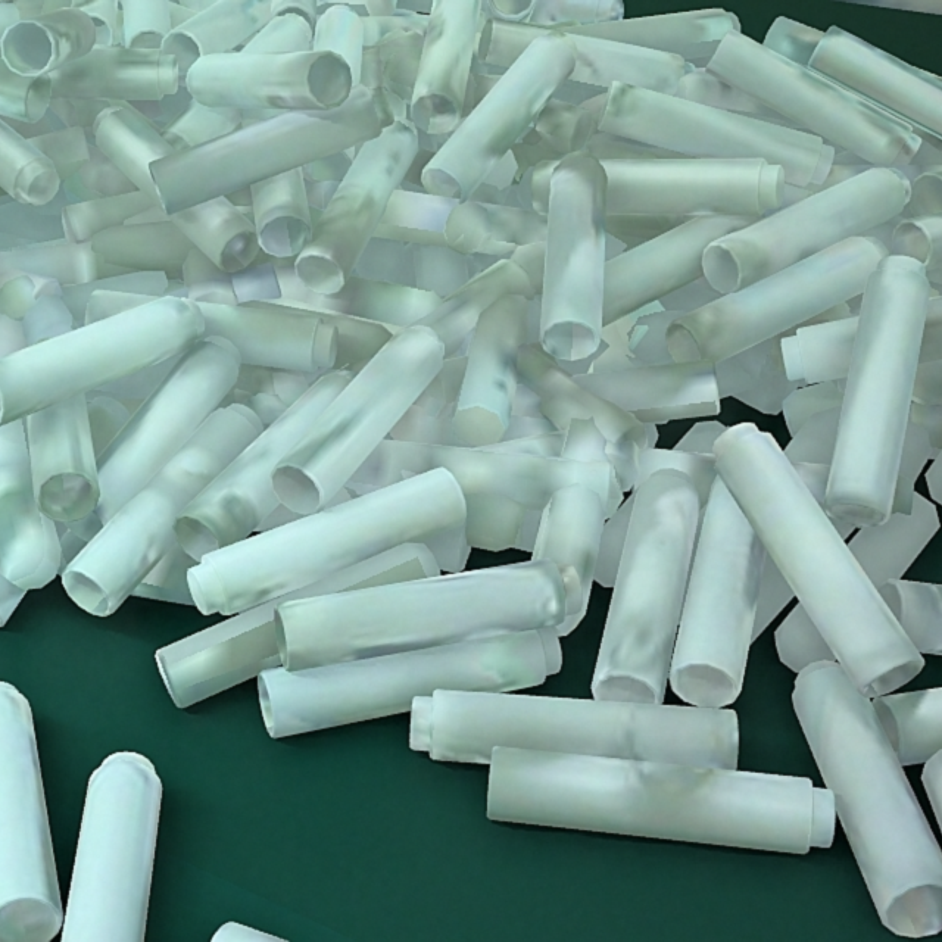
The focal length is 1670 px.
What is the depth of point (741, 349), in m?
0.531
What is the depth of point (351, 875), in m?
0.401
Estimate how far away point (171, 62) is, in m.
0.603
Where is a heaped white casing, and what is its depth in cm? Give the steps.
Pixel: (805, 552)
Opposite edges: (727, 429), (898, 687)
Apparent size = √((898 − 727)² + (687 − 429)²) = 310 px
Real size ≈ 8.1 cm
Distance = focal length × real size / apparent size = 1670 × 8.1 / 310 = 43.6 cm
